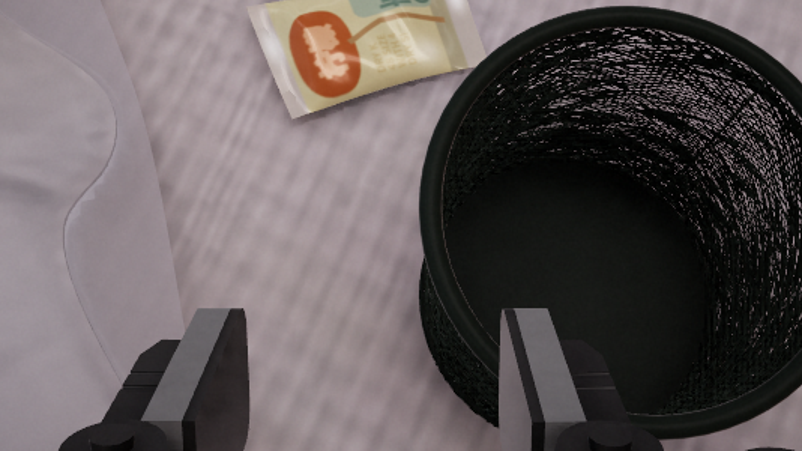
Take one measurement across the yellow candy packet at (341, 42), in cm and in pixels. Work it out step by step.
True size ≈ 6.4 cm
Endpoints: (268, 63), (468, 6)
Apparent size = √((468 − 268)² + (63 − 6)²) = 208 px
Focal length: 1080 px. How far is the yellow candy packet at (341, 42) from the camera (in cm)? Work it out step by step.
Distance from the camera = focal length × true size ÷ apparent size = 1080 × 6.4 ÷ 208 = 33.2 cm
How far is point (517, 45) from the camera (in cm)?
22.8
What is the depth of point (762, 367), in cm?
23.1
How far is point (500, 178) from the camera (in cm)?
31.7
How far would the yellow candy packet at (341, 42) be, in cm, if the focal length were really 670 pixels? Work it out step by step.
Distance from the camera = focal length × true size ÷ apparent size = 670 × 6.4 ÷ 208 = 20.6 cm
